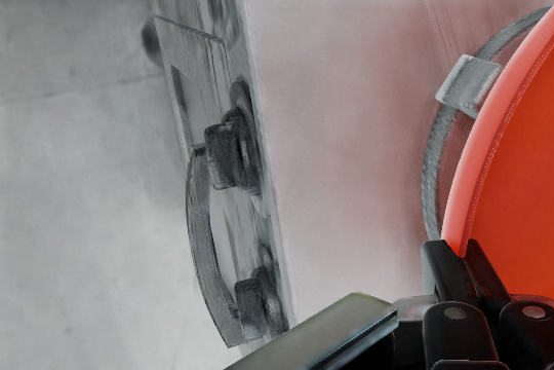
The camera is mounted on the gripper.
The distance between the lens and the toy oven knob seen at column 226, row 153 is 270 mm.
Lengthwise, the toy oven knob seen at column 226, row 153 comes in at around 33 mm.
